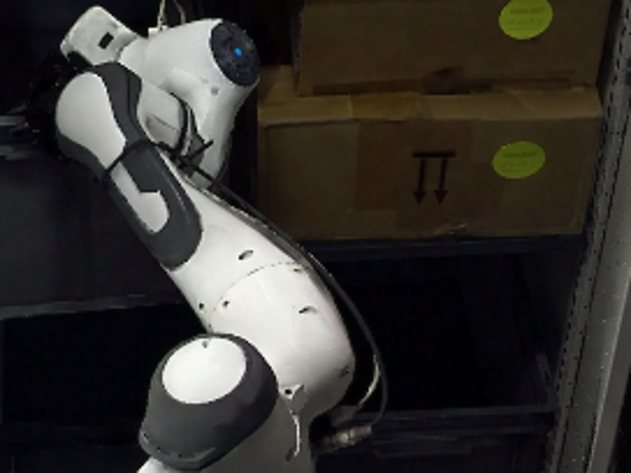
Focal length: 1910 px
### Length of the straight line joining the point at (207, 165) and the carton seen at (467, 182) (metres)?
0.60

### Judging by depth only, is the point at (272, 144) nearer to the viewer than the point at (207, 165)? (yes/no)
No.

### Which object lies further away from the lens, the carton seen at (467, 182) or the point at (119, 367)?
point at (119, 367)

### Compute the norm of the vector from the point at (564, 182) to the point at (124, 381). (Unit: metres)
1.00

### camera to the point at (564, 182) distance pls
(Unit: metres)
2.39

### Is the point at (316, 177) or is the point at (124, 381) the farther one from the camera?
point at (124, 381)

